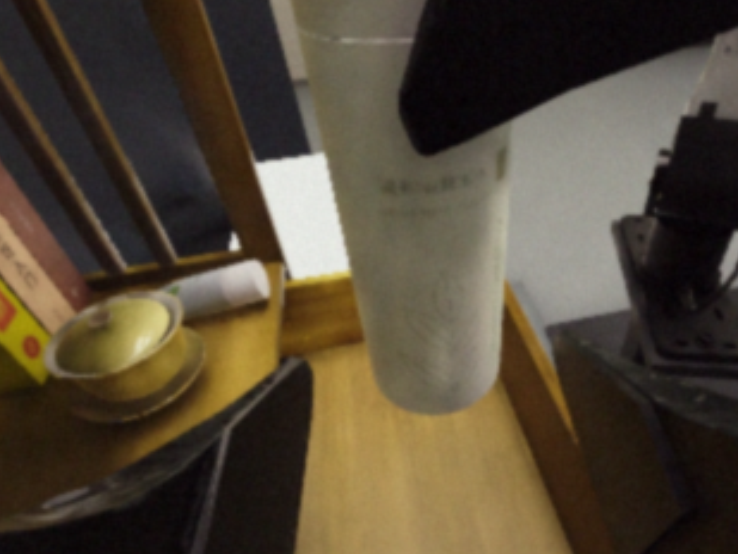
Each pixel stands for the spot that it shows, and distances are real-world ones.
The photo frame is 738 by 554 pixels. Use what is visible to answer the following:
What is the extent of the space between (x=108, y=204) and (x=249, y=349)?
123.4cm

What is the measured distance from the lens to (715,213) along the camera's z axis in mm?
302

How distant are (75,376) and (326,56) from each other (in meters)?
0.324

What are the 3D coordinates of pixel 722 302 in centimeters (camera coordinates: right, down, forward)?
(29.9, 2.1, 35.4)

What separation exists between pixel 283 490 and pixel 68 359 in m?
0.290

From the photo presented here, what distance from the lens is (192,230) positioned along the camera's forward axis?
1.628 metres

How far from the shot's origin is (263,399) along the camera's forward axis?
112 mm

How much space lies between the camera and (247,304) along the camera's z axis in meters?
0.471

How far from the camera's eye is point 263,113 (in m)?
1.605

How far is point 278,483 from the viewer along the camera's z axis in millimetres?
117

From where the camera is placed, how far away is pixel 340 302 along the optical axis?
541 mm

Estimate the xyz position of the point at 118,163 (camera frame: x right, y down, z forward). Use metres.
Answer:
(-0.210, -0.097, 0.447)

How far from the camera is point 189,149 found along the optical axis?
4.335 ft

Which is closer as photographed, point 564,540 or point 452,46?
point 452,46

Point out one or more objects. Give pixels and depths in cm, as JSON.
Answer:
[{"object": "lidded tea cup", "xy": [111, 383], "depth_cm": 34.6}, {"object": "brown book", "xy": [1, 185], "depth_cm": 43.3}]

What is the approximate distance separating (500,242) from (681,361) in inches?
12.05

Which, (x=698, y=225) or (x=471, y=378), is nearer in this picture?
(x=471, y=378)

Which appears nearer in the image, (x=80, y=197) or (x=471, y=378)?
(x=471, y=378)
